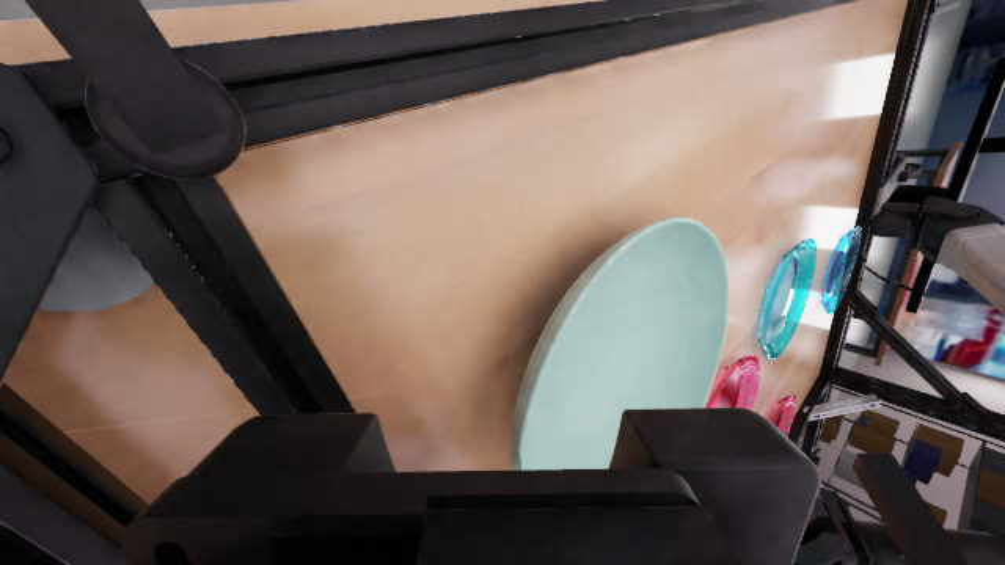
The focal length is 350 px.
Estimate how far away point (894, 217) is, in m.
0.61
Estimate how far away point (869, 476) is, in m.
0.32
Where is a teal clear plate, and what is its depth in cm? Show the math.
Pixel: (789, 303)
Edges: (766, 355), (804, 240)
Apparent size = sqrt((804 - 766)^2 + (355 - 240)^2) = 121 px
Actual size: about 15.1 cm
Distance = focal length * actual size / apparent size = 350 * 15.1 / 121 = 43.7 cm
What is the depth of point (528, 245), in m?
0.16
